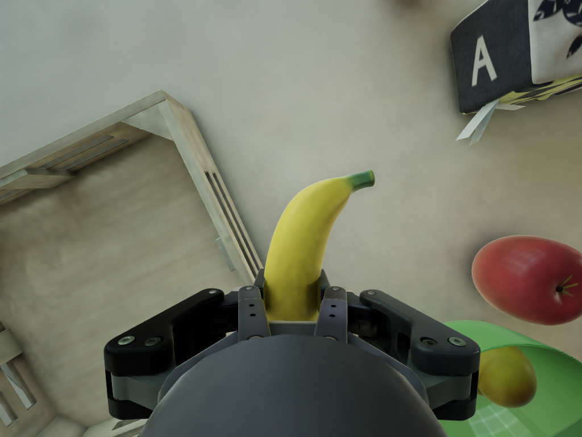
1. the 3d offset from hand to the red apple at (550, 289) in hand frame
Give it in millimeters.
199 mm to the right, 8 mm down, 6 mm forward.
